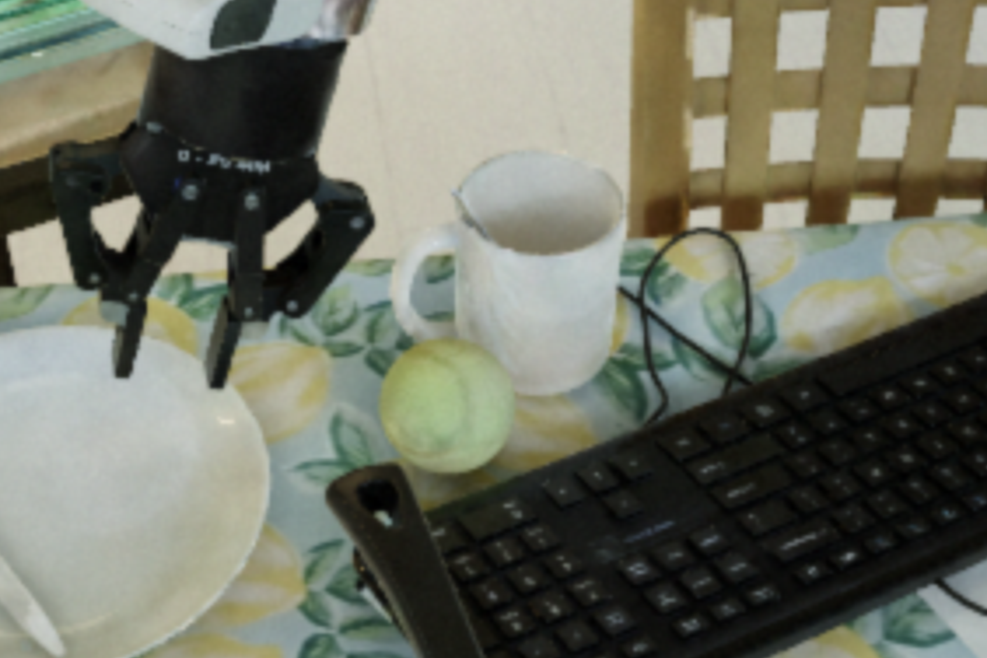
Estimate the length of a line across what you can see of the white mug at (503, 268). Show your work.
Real span: about 11.1 cm
Opposite edges: (395, 256), (619, 281)
Apparent span = sqrt((619 - 395)^2 + (281 - 256)^2) = 225 px
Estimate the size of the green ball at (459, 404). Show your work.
Real span: about 6.5 cm
Opposite edges: (378, 404), (514, 404)
Apparent span = 514 - 378 = 136 px
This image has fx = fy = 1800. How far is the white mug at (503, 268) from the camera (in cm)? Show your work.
Depth = focal length * real span / apparent span = 1800 * 11.1 / 225 = 88.8 cm
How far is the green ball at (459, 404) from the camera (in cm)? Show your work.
Depth = focal length * real span / apparent span = 1800 * 6.5 / 136 = 86.0 cm
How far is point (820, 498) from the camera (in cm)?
81.9
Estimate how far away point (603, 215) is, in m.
0.912
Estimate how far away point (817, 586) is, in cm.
77.9
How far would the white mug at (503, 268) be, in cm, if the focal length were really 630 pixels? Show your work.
Depth = focal length * real span / apparent span = 630 * 11.1 / 225 = 31.1 cm
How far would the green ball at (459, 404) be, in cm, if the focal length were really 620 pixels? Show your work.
Depth = focal length * real span / apparent span = 620 * 6.5 / 136 = 29.6 cm
